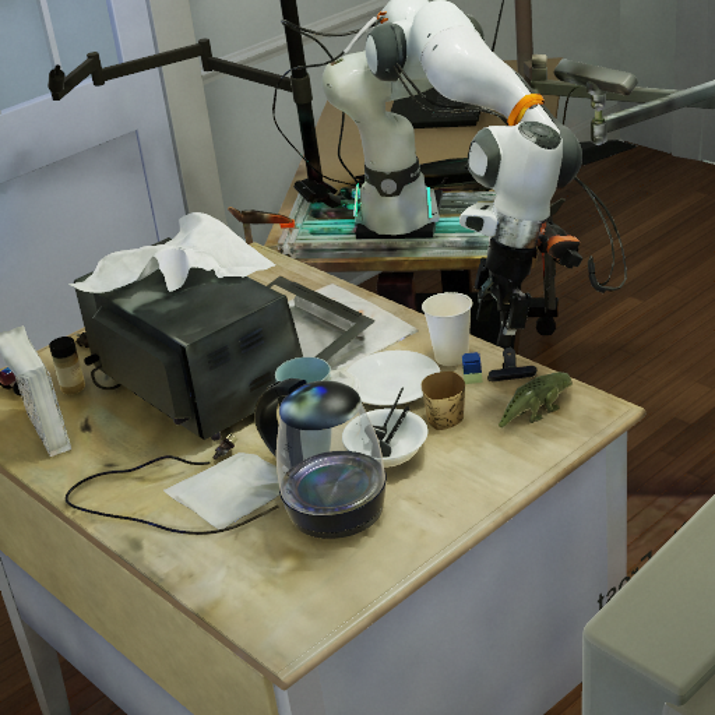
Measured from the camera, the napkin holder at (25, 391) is 217 cm away.
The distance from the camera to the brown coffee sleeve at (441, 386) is 218 cm.
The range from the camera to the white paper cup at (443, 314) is 231 cm.
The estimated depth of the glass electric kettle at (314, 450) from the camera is 184 cm.
